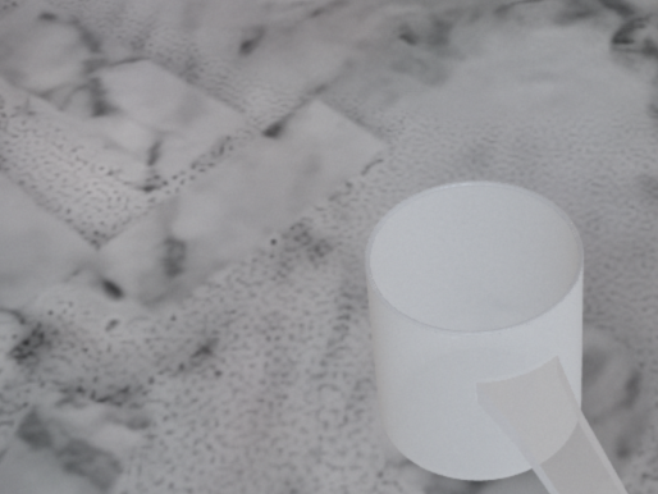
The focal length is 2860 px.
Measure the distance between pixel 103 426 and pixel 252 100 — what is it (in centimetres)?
11.2

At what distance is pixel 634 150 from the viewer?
69.7 centimetres

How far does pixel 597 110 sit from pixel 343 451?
126mm

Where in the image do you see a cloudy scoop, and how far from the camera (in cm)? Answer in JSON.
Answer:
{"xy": [515, 396], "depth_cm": 59.6}

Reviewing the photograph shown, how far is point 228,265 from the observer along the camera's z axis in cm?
67.8

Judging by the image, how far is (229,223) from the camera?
688 mm

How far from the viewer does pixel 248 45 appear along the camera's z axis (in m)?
0.734

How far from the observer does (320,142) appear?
2.318 feet

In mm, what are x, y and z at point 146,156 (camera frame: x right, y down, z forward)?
(-45, -22, 707)

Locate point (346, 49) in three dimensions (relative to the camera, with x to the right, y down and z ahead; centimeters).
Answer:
(0.4, -5.0, 73.1)

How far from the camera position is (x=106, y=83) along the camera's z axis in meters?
0.727

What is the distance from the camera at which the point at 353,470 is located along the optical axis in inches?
24.79

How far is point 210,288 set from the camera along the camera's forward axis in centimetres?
67.3
